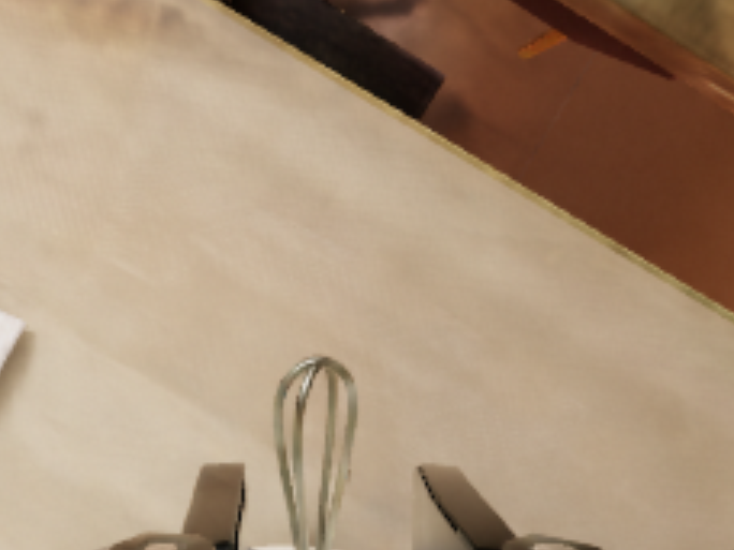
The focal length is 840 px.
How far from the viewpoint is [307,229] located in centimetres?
21.5

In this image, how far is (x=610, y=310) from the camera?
0.745 feet

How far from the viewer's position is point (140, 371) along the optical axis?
21.5 centimetres

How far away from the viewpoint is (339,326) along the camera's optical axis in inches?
8.64

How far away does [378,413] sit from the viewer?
224 mm

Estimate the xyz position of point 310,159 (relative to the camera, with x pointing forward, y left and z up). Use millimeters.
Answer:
(212, 15, 30)

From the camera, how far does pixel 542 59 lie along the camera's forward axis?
1.12 m

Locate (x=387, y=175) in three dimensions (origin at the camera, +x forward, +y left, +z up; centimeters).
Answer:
(21.5, -0.5, 2.6)

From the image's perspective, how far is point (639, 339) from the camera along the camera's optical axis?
0.23 m

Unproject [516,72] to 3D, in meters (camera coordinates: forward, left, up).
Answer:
(1.117, -0.192, 0.269)

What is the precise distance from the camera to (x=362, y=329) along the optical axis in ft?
0.72

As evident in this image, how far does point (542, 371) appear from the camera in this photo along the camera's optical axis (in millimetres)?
228

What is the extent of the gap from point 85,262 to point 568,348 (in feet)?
0.42
